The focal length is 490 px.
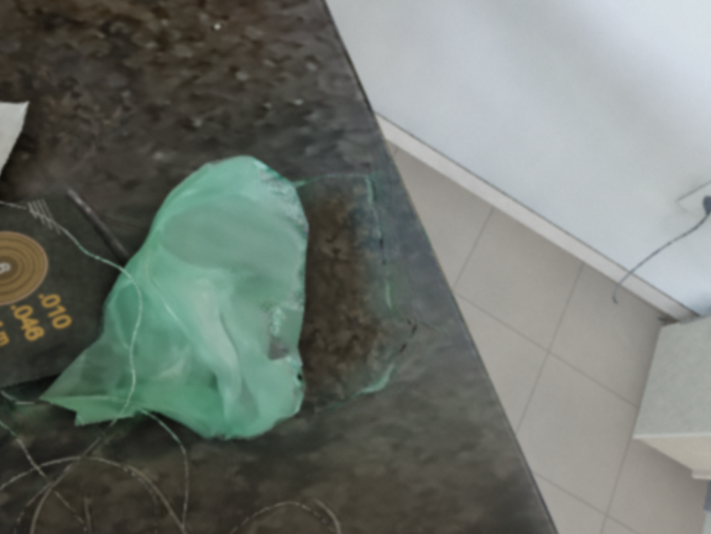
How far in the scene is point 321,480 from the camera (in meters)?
0.37

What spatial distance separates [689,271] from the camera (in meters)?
1.30

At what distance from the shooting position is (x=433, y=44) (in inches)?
44.62

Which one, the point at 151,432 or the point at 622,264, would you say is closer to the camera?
the point at 151,432

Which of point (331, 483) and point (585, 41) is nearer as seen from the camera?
point (331, 483)

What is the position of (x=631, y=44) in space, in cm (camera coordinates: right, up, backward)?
(50.6, 39.7, -93.3)

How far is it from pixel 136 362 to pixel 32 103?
0.747 feet

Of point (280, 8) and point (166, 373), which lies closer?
point (166, 373)

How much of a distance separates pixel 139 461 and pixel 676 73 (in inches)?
42.17

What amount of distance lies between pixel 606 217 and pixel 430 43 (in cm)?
62.8

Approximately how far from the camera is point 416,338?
0.43 metres

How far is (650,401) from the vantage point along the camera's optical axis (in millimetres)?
1290

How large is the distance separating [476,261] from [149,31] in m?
1.06

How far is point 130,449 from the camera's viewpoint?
345 millimetres

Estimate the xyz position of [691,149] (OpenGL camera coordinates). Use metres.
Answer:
(0.703, 0.237, -1.033)

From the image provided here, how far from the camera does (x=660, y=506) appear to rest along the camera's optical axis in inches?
48.89

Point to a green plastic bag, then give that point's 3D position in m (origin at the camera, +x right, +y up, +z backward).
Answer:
(243,228), at (-0.080, 0.024, -0.367)

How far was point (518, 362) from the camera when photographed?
129.3 centimetres
